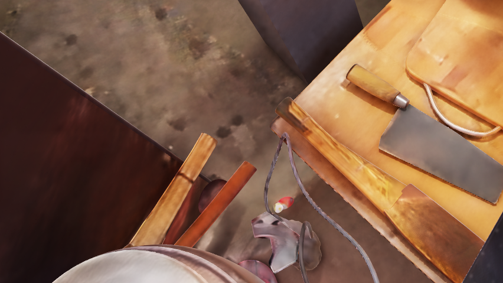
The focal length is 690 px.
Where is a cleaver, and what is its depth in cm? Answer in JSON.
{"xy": [483, 172], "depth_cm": 91.5}
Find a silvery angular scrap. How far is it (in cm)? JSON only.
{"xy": [270, 229], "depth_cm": 108.1}
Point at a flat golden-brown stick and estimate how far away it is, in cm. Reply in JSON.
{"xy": [153, 224], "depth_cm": 100.3}
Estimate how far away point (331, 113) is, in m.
1.00
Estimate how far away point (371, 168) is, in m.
0.93
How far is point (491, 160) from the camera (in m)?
0.92
